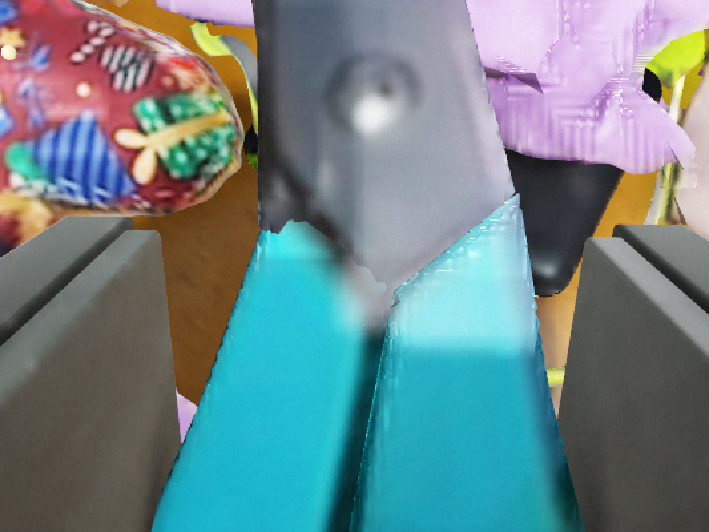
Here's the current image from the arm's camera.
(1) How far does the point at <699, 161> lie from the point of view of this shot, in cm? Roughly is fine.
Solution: The point at <699, 161> sits about 16 cm away.
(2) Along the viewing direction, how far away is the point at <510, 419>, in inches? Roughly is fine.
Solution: About 2 in from the camera.
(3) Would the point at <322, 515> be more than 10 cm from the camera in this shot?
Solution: no
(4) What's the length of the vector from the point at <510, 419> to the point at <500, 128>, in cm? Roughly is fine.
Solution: Best guess: 10 cm.
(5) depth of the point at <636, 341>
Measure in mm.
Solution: Maybe 50 mm.
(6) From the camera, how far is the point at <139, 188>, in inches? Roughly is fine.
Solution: The depth is 6 in.
